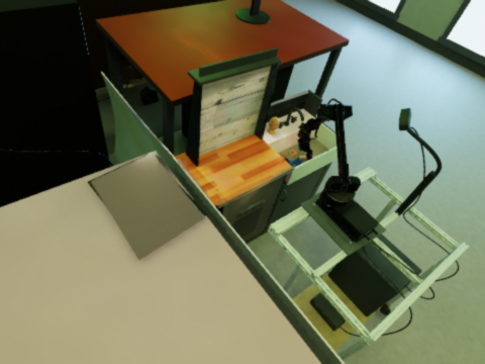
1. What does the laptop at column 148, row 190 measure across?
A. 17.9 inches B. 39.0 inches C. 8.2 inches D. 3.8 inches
C.
